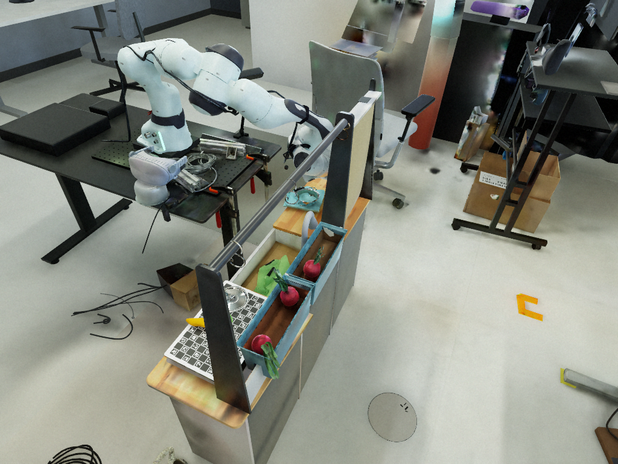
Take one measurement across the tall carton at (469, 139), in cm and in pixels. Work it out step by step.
Real span ≈ 39.1 cm
Edge pixels: (460, 160), (482, 113)
Span in pixels = √((482 − 460)² + (160 − 113)²) = 52 px
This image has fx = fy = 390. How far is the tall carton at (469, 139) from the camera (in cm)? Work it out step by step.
Distance from the camera = focal length × real span / span in pixels = 390 × 39.1 / 52 = 293.2 cm
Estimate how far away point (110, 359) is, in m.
1.715
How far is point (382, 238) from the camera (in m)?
2.372
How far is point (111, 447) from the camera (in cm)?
144.9
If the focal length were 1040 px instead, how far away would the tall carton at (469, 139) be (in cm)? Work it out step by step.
Distance from the camera = focal length × real span / span in pixels = 1040 × 39.1 / 52 = 782.0 cm
